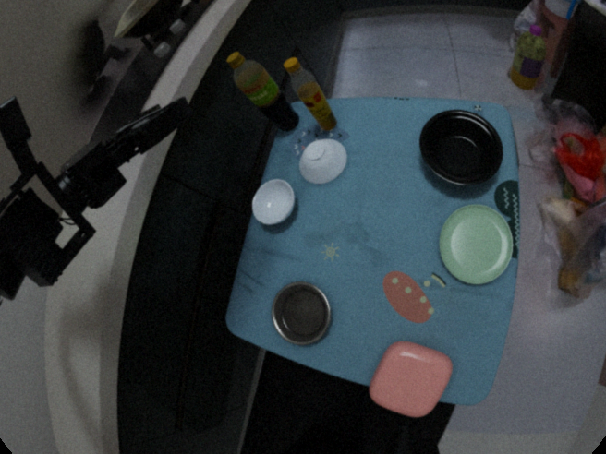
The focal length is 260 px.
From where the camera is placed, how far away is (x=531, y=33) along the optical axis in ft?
1.698

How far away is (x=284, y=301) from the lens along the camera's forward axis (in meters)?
0.502

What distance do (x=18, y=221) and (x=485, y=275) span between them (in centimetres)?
62.2

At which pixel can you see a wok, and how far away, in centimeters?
(135, 25), 47.4 centimeters

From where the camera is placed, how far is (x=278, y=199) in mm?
563

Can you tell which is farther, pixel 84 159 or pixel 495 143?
pixel 495 143

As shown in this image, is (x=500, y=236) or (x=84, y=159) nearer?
(x=84, y=159)

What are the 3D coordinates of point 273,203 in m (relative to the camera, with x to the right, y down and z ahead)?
(-0.064, -0.052, 0.566)

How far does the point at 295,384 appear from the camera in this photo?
0.645 metres

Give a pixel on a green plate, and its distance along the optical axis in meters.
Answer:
(478, 239), 0.376 meters

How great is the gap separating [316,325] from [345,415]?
1.151ft

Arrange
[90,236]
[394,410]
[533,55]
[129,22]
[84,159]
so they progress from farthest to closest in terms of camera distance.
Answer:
[533,55], [129,22], [394,410], [90,236], [84,159]

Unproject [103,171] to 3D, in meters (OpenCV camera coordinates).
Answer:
(-0.207, -0.055, 0.208)

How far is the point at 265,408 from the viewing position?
65.7 cm

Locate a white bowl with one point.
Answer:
[274, 209]

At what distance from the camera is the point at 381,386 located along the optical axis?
362 mm

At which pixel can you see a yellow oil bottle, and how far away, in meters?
[318,101], 0.466 meters

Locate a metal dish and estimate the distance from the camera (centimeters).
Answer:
(289, 318), 48.9 centimeters

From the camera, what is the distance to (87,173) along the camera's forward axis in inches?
7.25

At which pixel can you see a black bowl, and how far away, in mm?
[456,141], 430 mm

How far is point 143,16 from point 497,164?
934mm

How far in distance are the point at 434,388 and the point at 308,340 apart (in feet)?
0.792

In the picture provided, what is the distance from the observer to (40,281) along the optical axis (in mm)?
168
